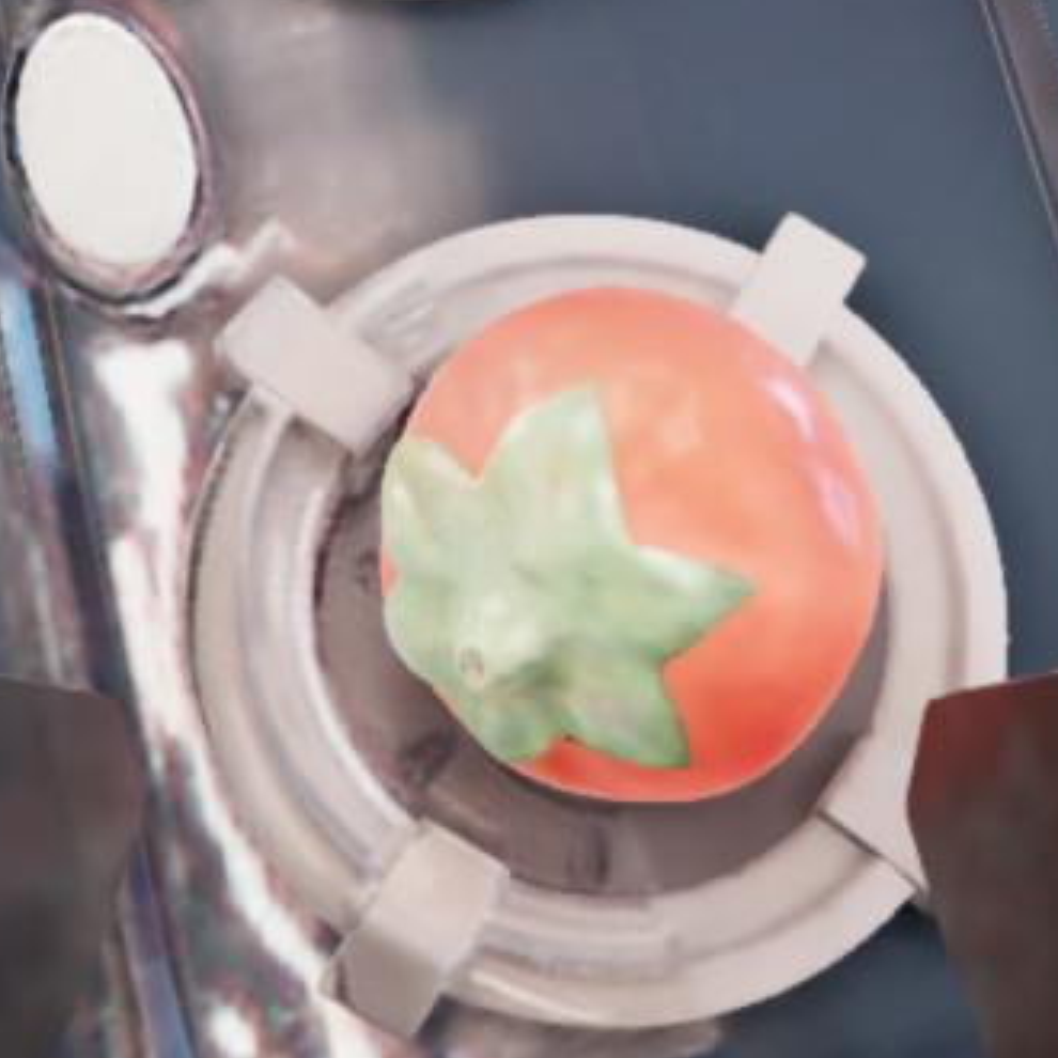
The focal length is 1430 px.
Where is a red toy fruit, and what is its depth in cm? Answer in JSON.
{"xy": [556, 543], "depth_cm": 9.9}
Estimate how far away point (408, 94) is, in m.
0.152
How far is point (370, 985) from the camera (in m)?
0.125
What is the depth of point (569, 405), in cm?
9.9
